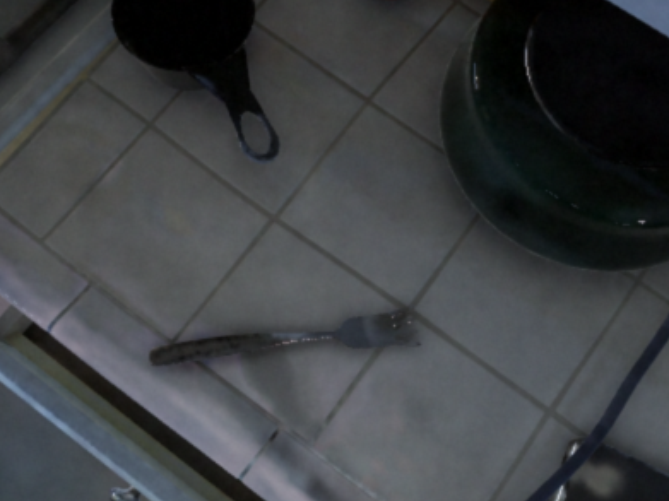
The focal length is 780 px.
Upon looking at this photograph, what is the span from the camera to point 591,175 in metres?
0.452

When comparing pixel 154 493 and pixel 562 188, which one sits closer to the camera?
pixel 562 188

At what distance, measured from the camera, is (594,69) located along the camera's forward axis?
1.902ft

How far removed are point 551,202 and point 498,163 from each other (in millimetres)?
40

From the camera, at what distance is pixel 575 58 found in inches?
22.91

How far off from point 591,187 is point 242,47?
24.0 cm

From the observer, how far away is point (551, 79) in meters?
0.575

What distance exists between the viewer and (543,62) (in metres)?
0.579

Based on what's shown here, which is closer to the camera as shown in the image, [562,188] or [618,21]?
[562,188]

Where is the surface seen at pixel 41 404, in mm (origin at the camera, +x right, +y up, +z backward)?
(-201, -106, -528)

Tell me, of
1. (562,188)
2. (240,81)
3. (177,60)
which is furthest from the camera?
(177,60)

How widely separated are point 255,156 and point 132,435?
0.226 meters

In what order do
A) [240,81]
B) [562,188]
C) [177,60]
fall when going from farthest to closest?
[177,60] → [240,81] → [562,188]

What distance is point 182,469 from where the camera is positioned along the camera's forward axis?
553 mm

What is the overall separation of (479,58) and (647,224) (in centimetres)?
14.0

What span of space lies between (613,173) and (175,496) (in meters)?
0.344

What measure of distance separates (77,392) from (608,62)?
459 millimetres

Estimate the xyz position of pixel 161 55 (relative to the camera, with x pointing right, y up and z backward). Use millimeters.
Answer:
(-124, 139, -567)

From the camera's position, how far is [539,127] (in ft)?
1.507

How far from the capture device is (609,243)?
477 millimetres

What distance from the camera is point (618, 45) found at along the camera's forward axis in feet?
1.916

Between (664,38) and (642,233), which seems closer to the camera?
(642,233)

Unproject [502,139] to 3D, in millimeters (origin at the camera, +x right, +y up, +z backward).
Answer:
(99, 65, -465)
